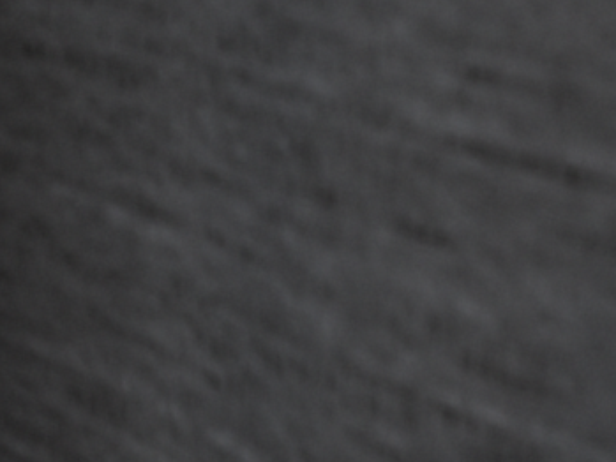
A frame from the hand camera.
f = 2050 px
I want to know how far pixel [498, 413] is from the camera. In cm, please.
13.1cm, roughly.
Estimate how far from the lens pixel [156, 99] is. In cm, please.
16.3cm, roughly.
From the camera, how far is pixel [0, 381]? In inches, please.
Depth: 7.4in.
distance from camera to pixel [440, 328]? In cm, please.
13.4cm.
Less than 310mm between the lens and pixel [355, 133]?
yep
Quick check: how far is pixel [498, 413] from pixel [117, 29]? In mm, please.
Close to 53mm.
